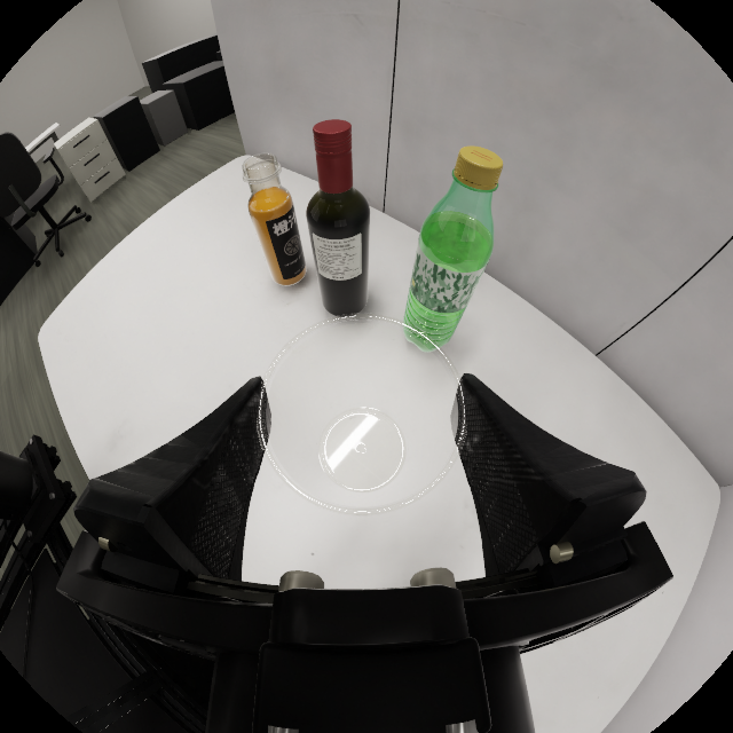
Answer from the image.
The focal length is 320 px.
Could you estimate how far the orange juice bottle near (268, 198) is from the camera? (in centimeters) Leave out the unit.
28.8
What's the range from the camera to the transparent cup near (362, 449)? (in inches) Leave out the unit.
7.4
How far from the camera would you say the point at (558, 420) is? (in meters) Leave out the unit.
0.343
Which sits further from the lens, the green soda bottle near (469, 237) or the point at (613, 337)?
point at (613, 337)
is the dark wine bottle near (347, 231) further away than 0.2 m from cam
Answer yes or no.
yes
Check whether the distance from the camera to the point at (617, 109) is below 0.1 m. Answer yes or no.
no
